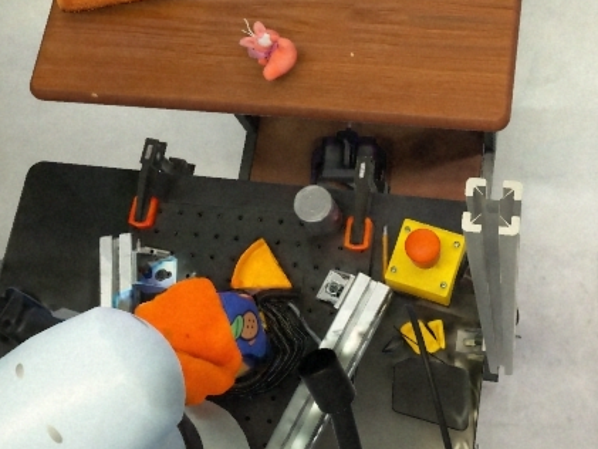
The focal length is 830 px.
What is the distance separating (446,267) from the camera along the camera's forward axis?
2.895 feet

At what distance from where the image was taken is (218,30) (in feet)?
3.43

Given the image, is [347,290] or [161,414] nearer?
[161,414]

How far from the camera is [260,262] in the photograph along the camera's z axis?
975 mm

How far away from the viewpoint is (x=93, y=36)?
1085mm

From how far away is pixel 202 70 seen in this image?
1.03m

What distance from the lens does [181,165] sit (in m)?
1.09

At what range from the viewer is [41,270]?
1056 mm

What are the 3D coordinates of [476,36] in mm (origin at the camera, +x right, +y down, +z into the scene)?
(209, -222, 963)

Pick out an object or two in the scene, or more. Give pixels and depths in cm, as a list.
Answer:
- pink plush toy (270,46): 98.8 cm
- grey cylinder (325,215): 91.2 cm
- yellow emergency stop box (433,257): 84.4 cm

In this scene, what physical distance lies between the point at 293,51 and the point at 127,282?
32.6cm

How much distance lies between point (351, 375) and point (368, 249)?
5.72 inches

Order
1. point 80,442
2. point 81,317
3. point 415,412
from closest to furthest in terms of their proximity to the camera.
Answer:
point 80,442 < point 81,317 < point 415,412

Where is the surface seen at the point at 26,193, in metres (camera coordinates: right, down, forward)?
(-0.342, -0.039, 1.092)

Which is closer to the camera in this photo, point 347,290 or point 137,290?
point 347,290

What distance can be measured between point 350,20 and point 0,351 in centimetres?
57.8

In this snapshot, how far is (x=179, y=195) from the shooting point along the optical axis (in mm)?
1042
